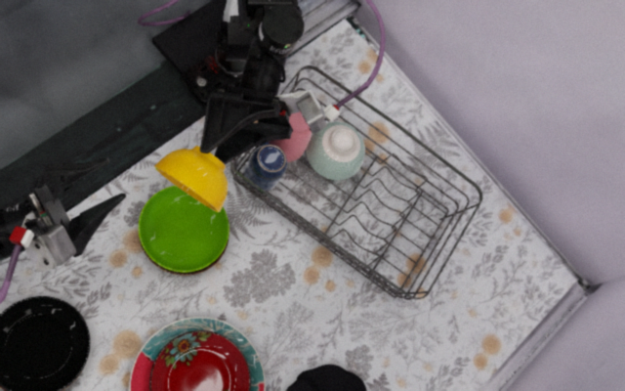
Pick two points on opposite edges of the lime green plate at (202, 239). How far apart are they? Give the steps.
True span ≈ 15.1 cm
Opposite edges: (140, 213), (222, 251)
Span in pixels = sqrt((222 - 140)^2 + (251 - 213)^2) = 90 px
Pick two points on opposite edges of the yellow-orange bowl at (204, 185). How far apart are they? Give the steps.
True span ≈ 9.7 cm
Opposite edges: (169, 153), (227, 192)
Span in pixels = sqrt((227 - 169)^2 + (192 - 153)^2) = 70 px
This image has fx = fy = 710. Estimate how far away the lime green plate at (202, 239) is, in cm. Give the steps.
Depth = focal length * true span / span in pixels = 710 * 15.1 / 90 = 119.1 cm
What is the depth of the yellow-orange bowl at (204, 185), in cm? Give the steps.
Depth = focal length * true span / span in pixels = 710 * 9.7 / 70 = 98.4 cm
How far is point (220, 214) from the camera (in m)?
1.229
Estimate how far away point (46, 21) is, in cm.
128.0
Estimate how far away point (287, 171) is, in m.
1.311
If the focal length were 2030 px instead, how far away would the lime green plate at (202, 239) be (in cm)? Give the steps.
Depth = focal length * true span / span in pixels = 2030 * 15.1 / 90 = 340.6 cm
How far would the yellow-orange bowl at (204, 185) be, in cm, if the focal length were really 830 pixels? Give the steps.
Depth = focal length * true span / span in pixels = 830 * 9.7 / 70 = 115.0 cm
